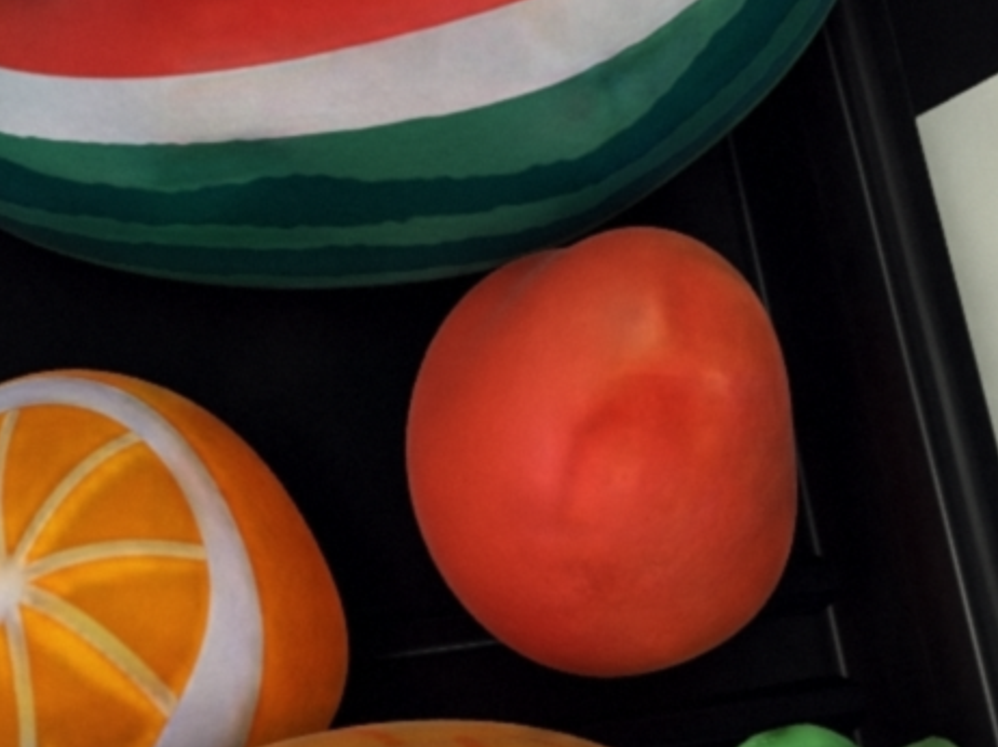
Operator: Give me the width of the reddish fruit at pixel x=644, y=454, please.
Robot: 1.8 inches
